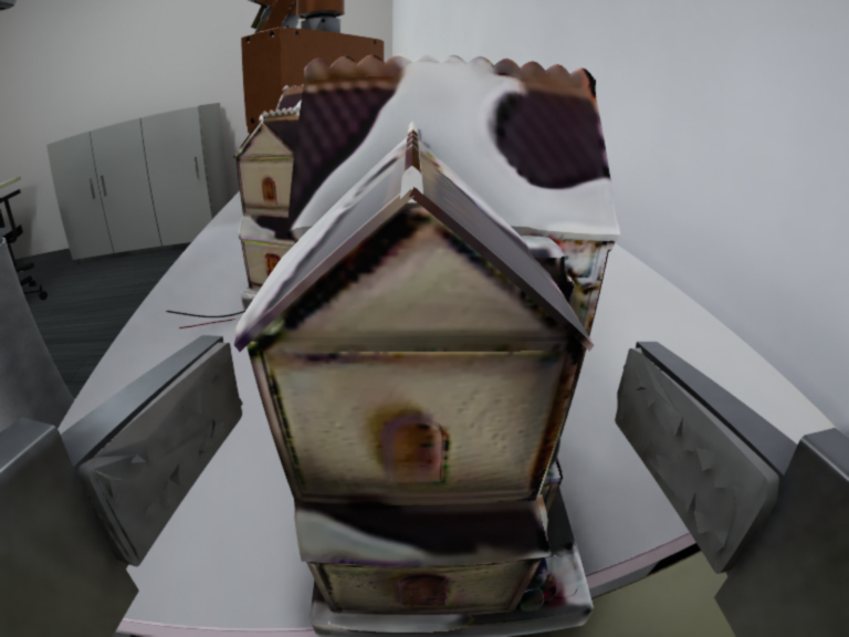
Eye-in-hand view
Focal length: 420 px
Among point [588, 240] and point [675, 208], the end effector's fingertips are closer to point [588, 240].
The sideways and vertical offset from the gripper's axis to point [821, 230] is twenty-eight centimetres right and three centimetres up.
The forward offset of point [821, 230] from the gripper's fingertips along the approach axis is fifteen centimetres.
